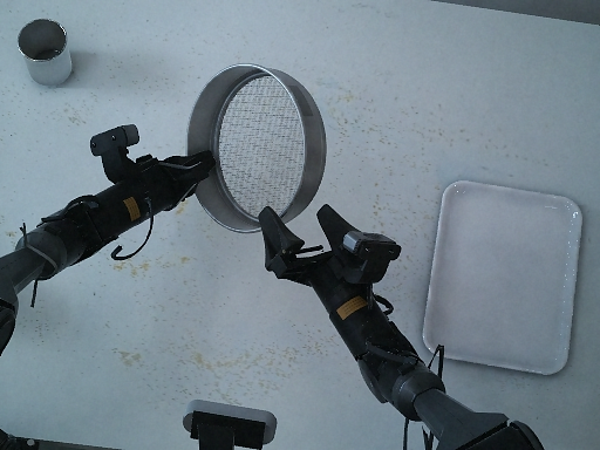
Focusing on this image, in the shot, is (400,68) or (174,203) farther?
(400,68)

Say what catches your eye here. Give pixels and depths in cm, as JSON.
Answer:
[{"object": "silver metal sieve", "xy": [223, 91], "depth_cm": 181.2}, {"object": "white tray", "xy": [515, 256], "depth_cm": 195.1}, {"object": "metal beaker", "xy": [46, 54], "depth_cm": 206.3}]

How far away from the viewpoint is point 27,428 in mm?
1847

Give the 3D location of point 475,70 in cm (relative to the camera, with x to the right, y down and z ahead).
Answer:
(25.5, -22.4, 206.8)

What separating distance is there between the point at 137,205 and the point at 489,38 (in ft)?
2.135

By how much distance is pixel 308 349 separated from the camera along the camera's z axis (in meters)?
1.896

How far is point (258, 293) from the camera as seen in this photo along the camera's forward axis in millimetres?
1926

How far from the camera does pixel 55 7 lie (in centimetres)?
209.6

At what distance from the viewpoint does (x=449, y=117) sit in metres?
2.037

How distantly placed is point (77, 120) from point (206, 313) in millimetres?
347

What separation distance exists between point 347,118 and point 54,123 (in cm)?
41.7

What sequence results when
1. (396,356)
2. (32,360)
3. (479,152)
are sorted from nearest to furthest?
(396,356), (32,360), (479,152)

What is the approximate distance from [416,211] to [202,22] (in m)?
0.428

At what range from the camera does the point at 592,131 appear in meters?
2.032

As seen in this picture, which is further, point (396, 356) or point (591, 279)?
point (591, 279)

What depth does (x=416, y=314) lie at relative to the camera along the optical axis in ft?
6.295

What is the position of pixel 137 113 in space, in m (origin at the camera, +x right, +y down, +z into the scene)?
(-0.232, -0.160, 2.030)

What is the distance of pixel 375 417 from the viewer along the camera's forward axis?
1862 millimetres
